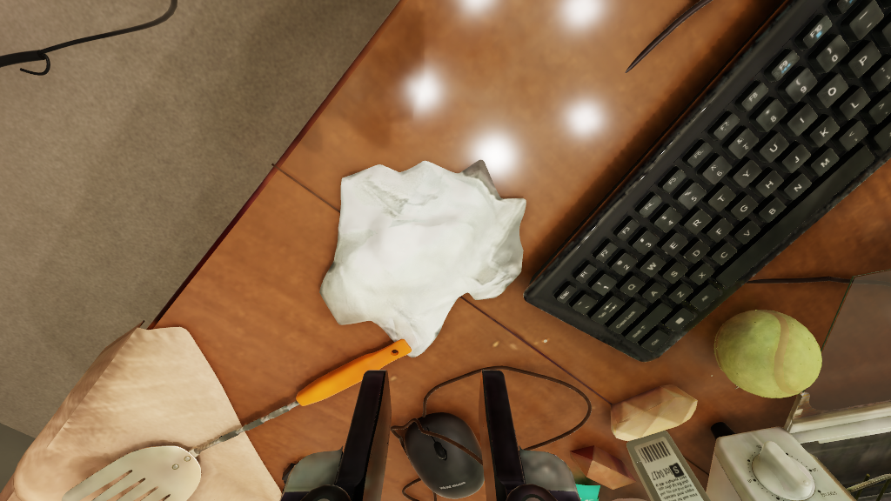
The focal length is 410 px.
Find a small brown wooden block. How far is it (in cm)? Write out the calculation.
Location: (614, 475)
Opposite edges: (570, 450), (631, 483)
Span in pixels = √((631 − 570)² + (483 − 450)²) = 69 px
Physical span ≈ 6.6 cm
Depth = focal length × physical span ÷ span in pixels = 410 × 6.6 ÷ 69 = 39.2 cm
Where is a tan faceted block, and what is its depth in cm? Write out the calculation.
Location: (679, 404)
Opposite edges: (611, 425), (693, 397)
Span in pixels = √((693 − 611)² + (425 − 397)²) = 87 px
Physical span ≈ 7.1 cm
Depth = focal length × physical span ÷ span in pixels = 410 × 7.1 ÷ 87 = 33.5 cm
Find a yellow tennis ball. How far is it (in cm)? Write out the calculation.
Location: (747, 357)
Opposite edges: (736, 385), (799, 321)
Span in pixels = √((799 − 736)² + (385 − 321)²) = 90 px
Physical span ≈ 6.2 cm
Depth = focal length × physical span ÷ span in pixels = 410 × 6.2 ÷ 90 = 28.2 cm
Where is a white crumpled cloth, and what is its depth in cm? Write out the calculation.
Location: (405, 228)
Opposite edges: (337, 236), (519, 273)
Span in pixels = √((519 − 337)² + (273 − 236)²) = 186 px
Physical span ≈ 12.9 cm
Depth = focal length × physical span ÷ span in pixels = 410 × 12.9 ÷ 186 = 28.4 cm
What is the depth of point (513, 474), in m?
0.092
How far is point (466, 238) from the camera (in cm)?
27.1
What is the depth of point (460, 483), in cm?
35.6
